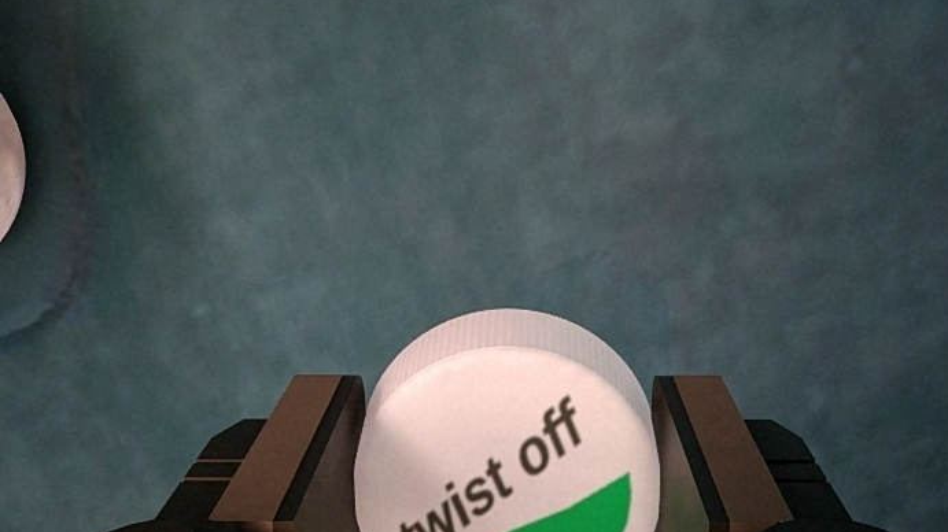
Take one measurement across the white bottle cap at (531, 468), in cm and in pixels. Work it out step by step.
Physical size ≈ 3.1 cm
Edge pixels: (353, 468), (659, 468)
Size in pixels = 659 − 353 = 306 px
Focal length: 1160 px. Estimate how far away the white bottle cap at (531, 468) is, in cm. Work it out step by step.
Distance = focal length × physical size ÷ size in pixels = 1160 × 3.1 ÷ 306 = 11.8 cm
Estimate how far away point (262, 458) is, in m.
0.100
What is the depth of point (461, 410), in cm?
11.6
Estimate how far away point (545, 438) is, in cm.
11.7
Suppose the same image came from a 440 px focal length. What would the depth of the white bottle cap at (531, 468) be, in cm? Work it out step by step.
Distance = focal length × physical size ÷ size in pixels = 440 × 3.1 ÷ 306 = 4.5 cm
